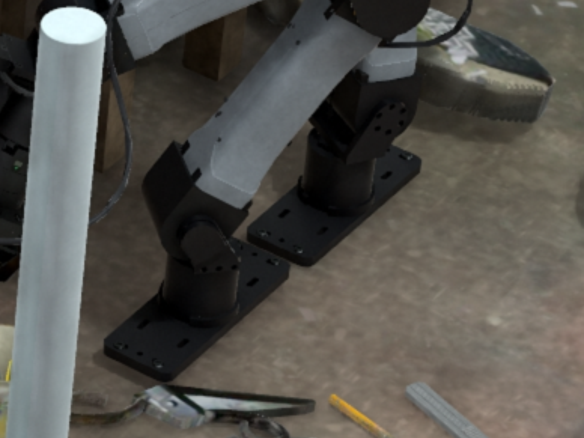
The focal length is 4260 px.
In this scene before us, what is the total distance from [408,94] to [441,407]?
1.003 ft

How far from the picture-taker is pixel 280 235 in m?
3.74

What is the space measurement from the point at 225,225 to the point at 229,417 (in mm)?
160

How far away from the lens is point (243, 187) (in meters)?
3.53

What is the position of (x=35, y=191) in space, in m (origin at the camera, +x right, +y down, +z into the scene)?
(-0.160, -0.017, 2.652)

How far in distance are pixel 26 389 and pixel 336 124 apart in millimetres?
1060

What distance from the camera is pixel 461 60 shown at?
3851 millimetres

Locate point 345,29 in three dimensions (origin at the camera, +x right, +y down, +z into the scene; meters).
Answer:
(0.043, -0.154, 3.456)

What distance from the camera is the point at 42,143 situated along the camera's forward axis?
8.622 ft

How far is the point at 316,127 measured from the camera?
3762 millimetres

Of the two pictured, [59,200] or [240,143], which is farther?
[240,143]

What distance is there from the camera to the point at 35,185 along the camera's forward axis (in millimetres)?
2649

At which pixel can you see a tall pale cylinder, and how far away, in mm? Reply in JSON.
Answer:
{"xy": [69, 112], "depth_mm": 2610}

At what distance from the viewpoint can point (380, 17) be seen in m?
3.44

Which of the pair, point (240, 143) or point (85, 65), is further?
point (240, 143)

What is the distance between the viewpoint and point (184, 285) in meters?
3.59

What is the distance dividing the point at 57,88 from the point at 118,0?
0.80 meters
